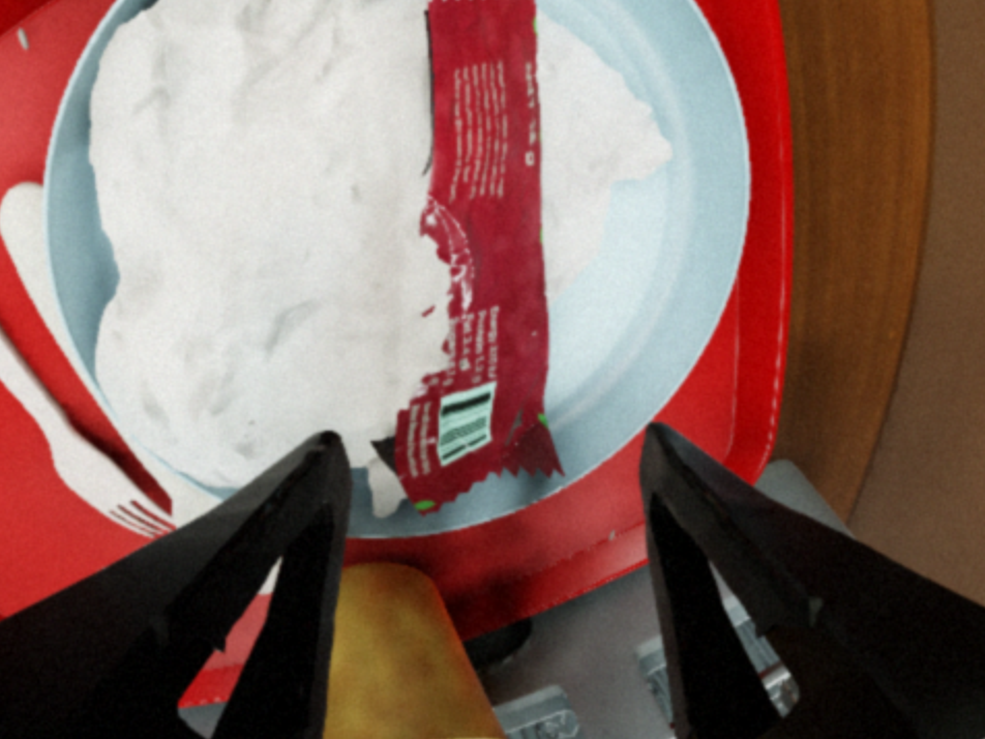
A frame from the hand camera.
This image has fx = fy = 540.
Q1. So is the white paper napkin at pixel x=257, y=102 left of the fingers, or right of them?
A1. The white paper napkin at pixel x=257, y=102? left.

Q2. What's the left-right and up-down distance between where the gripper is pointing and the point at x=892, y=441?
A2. Move 280 millimetres right and 154 millimetres down to align with the point at x=892, y=441.

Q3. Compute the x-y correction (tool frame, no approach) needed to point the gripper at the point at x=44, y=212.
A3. The move is 98 millimetres left and 48 millimetres up.

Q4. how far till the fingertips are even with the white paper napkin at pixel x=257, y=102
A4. Roughly 27 millimetres.

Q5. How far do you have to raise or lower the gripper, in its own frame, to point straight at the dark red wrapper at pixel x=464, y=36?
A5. It's 72 millimetres up.

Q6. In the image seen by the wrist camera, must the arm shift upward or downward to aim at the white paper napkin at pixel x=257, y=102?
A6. In the picture, up.

